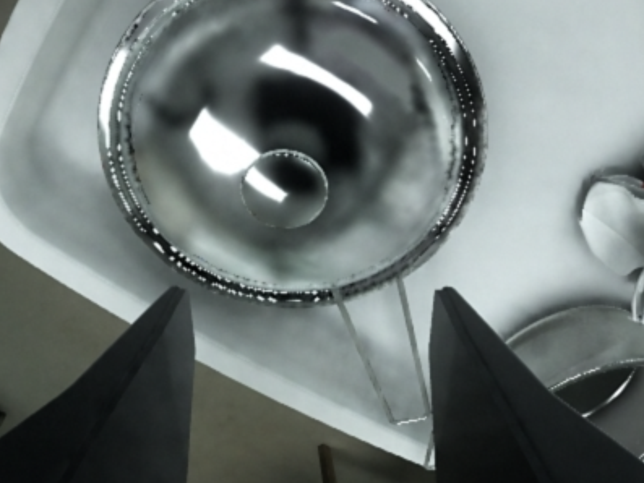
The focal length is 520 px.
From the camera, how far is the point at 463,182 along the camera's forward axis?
0.433ft

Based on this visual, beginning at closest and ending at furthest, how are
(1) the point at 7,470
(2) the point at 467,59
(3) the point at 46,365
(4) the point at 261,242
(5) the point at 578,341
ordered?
1. (1) the point at 7,470
2. (2) the point at 467,59
3. (4) the point at 261,242
4. (5) the point at 578,341
5. (3) the point at 46,365

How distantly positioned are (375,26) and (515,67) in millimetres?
58

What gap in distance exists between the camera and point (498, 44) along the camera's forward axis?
138 mm

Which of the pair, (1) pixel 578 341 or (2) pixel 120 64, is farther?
(1) pixel 578 341

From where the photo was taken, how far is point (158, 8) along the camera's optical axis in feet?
0.35

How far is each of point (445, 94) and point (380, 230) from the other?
0.04m

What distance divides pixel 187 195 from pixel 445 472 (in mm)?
90

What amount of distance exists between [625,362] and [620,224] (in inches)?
1.88

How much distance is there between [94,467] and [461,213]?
4.48 inches

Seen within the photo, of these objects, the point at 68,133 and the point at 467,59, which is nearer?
the point at 467,59

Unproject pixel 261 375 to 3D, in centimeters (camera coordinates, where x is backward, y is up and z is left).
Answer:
(-17.3, -4.5, 2.0)

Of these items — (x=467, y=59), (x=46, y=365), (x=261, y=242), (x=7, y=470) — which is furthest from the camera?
(x=46, y=365)

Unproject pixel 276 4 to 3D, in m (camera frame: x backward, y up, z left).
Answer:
(-0.104, 0.051, 0.010)

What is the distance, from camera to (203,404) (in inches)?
53.84

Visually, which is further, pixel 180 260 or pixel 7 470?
pixel 180 260

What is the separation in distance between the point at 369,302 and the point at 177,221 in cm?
8.6

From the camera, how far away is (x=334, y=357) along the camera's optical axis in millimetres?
196

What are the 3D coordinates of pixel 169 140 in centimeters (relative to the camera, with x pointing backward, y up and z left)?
(-11.9, 2.4, 3.6)

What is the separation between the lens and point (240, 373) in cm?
17.3

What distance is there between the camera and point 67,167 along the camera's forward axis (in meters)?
0.16

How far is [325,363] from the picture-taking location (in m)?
0.19

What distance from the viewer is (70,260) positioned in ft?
0.49
